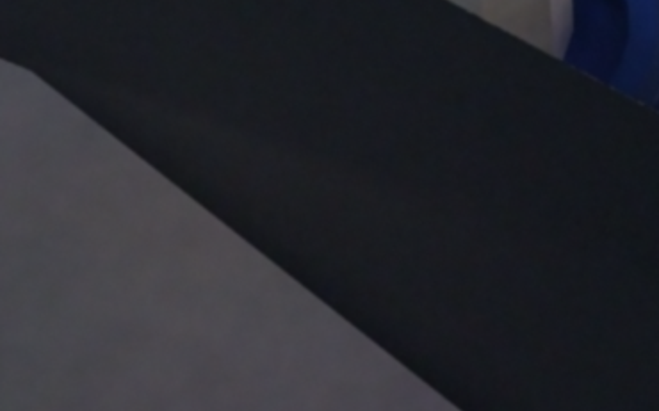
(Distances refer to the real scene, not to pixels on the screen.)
Measured point to point, pixel column 95, row 15 and pixel column 250, row 265 are 36mm apart.
From the lens, pixel column 148, row 347 is about 187mm away.
The distance from pixel column 148, row 347 to pixel column 244, row 228 is 16mm.
